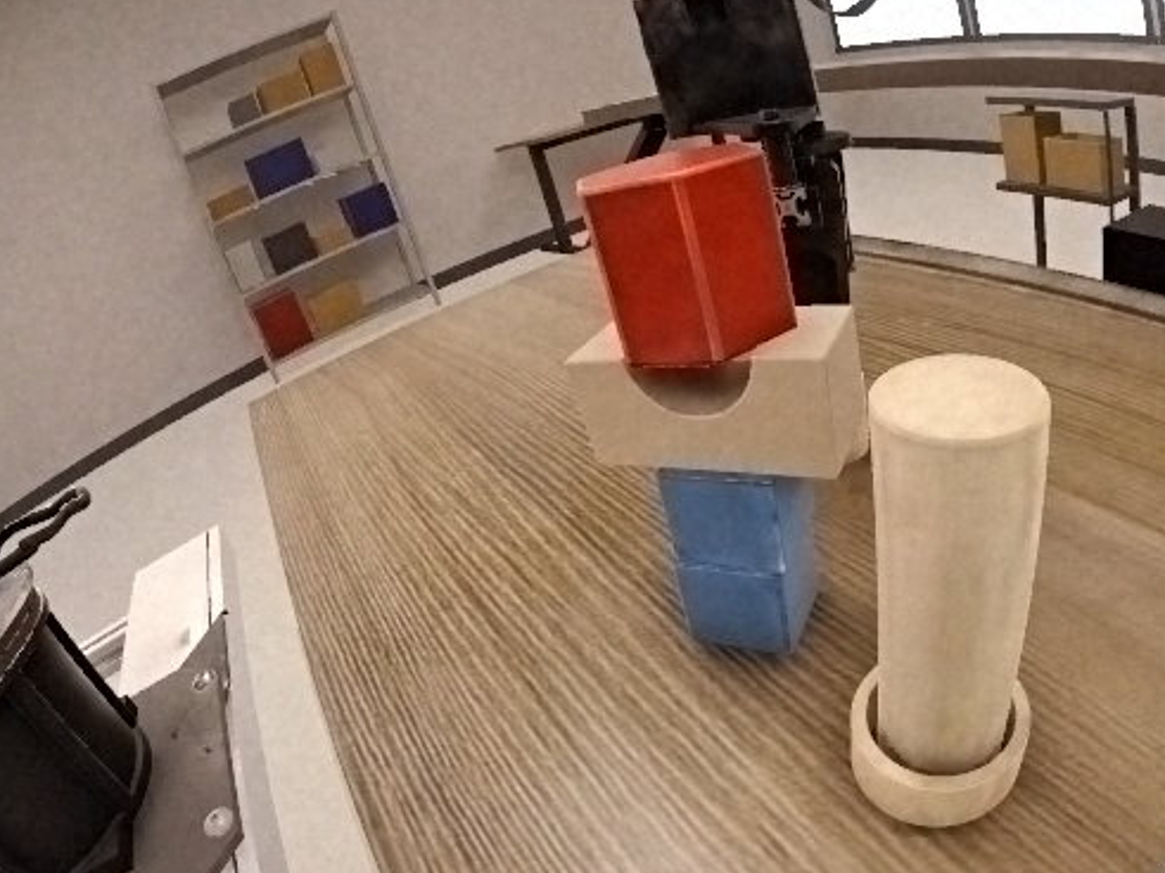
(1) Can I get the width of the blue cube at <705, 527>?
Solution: Approximately 3.6 centimetres
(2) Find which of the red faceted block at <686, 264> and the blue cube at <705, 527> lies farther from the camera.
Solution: The blue cube
